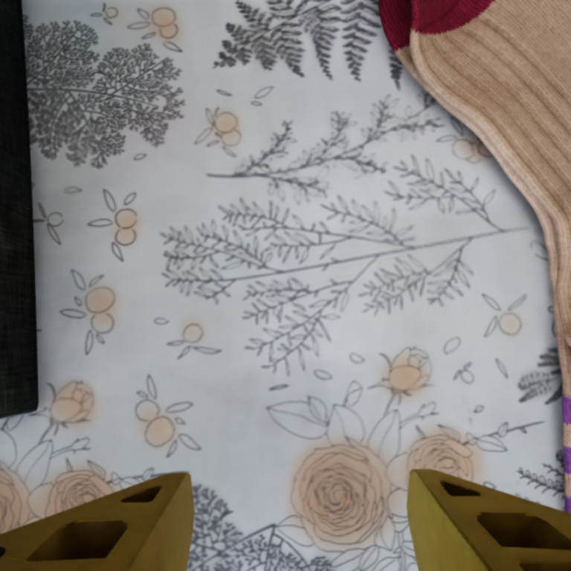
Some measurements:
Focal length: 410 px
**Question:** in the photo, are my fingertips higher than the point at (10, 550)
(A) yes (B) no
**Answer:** (A) yes

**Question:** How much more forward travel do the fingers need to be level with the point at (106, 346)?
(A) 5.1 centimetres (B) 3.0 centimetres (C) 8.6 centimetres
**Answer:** (C) 8.6 centimetres

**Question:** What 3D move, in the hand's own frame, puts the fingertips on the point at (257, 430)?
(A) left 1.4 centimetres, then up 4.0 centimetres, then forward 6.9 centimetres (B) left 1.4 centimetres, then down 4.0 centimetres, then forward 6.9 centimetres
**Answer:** (B) left 1.4 centimetres, then down 4.0 centimetres, then forward 6.9 centimetres

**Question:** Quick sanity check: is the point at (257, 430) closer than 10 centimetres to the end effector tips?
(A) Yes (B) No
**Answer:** (A) Yes

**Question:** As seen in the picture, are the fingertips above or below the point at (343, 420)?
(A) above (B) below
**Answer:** (B) below

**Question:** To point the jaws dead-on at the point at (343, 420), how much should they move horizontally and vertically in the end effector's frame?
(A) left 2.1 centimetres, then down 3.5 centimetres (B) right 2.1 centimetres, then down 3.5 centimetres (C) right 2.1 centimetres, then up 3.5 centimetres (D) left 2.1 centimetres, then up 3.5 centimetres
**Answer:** (B) right 2.1 centimetres, then down 3.5 centimetres

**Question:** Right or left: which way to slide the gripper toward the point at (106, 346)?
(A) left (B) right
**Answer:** (A) left

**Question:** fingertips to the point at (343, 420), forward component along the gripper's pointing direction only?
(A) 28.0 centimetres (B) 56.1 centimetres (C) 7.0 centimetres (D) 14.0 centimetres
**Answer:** (C) 7.0 centimetres

